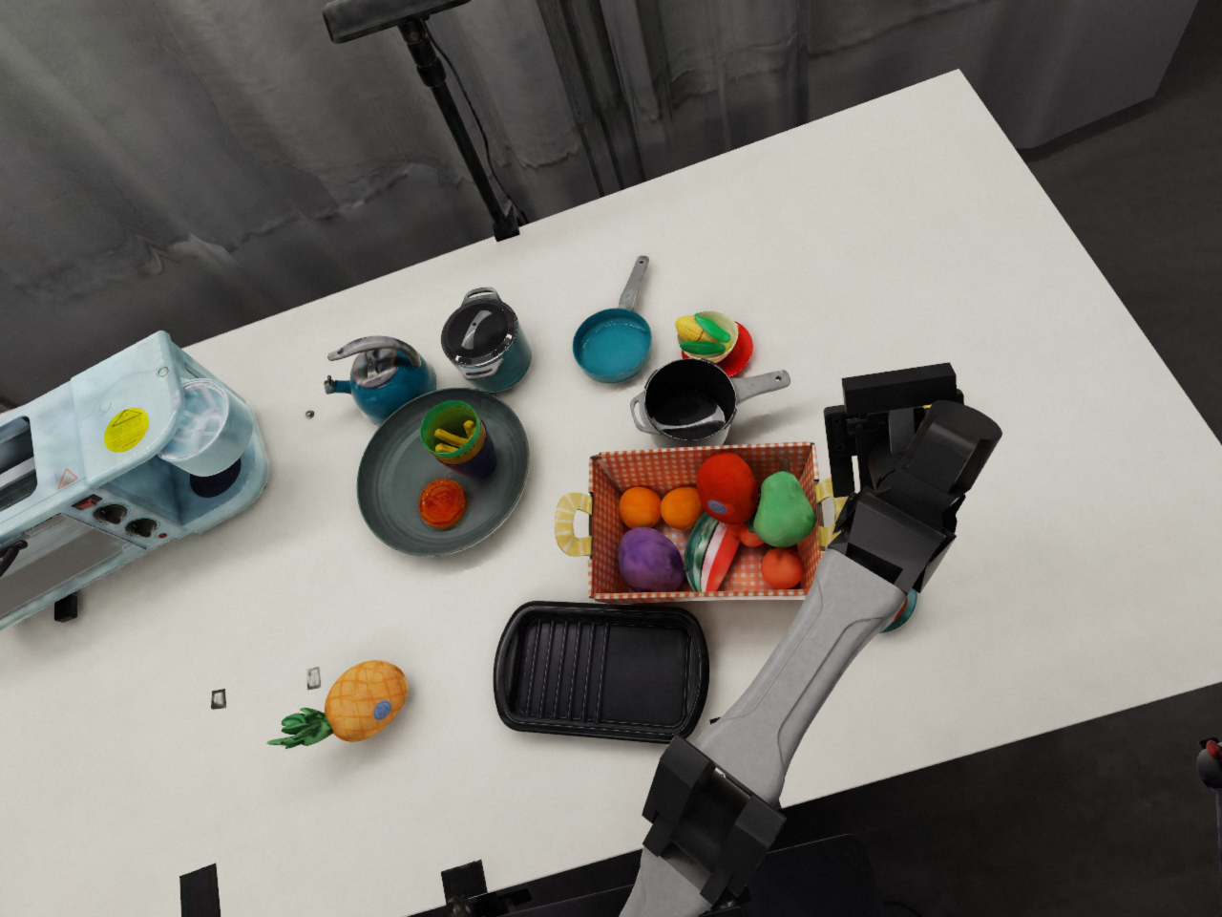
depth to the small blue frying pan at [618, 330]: 1.14m.
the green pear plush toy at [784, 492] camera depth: 0.87m.
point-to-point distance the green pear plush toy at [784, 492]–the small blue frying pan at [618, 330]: 0.40m.
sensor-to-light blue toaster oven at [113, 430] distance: 0.99m.
